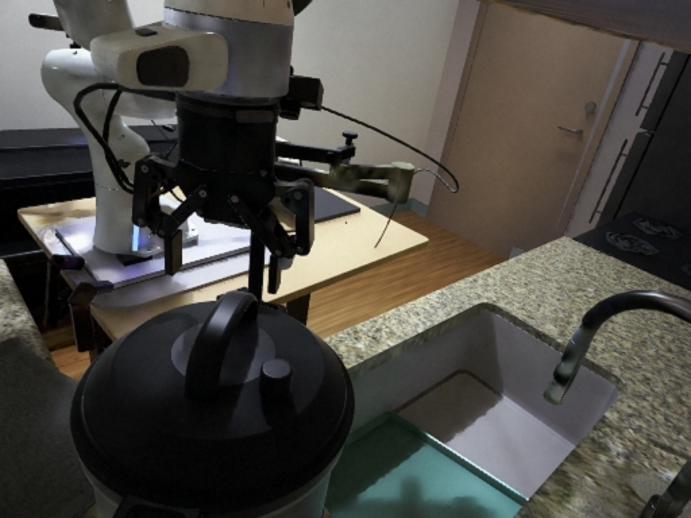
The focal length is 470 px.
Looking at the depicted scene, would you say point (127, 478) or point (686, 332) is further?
point (686, 332)

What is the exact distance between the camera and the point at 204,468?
37.8 cm

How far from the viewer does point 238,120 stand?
32.3cm

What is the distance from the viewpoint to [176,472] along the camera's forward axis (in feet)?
1.231

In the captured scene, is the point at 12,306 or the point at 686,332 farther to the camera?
the point at 686,332

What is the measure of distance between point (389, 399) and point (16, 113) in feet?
6.059

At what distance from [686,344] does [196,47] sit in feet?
4.101

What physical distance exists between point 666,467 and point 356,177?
0.683 meters

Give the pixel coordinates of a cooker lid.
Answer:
[281,401]

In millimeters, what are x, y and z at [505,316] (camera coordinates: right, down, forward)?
(379, 136, 1118)

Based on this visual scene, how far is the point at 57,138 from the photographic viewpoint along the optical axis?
1.861 m

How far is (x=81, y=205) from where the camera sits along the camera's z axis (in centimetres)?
126.0

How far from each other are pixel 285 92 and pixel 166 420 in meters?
0.281

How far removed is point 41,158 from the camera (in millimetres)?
1733

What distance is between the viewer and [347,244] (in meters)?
1.294

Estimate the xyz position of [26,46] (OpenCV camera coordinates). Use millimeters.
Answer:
(-1211, -806, 1791)

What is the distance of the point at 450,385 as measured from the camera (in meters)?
1.177

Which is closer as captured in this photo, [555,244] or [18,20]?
[555,244]
